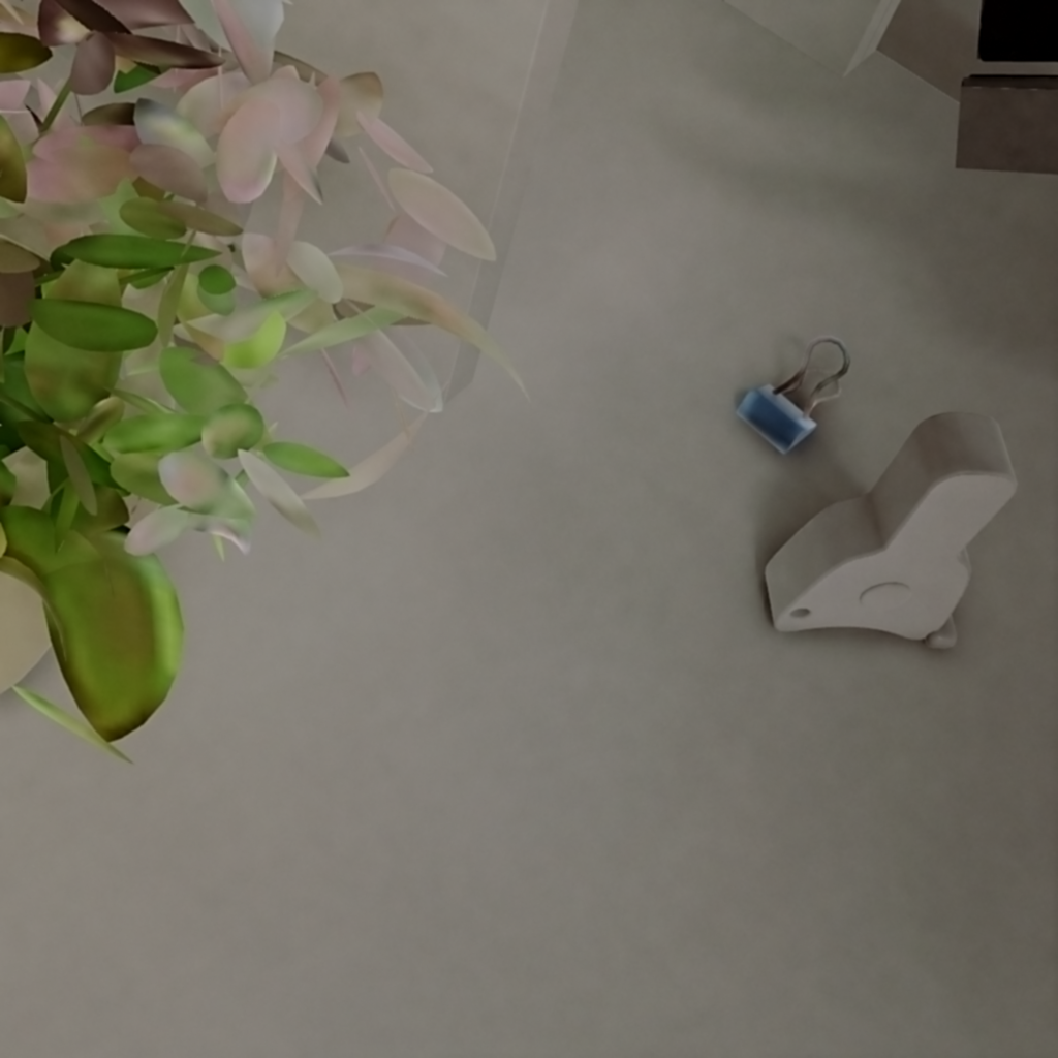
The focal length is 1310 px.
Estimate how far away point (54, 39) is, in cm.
28.1
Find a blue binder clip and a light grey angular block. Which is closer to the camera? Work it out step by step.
Blue binder clip: at (773, 424), depth ≈ 43.5 cm
Light grey angular block: at (877, 579), depth ≈ 37.4 cm
Depths: 37.4 < 43.5
Answer: light grey angular block
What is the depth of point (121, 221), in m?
0.267
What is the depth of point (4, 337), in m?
0.288
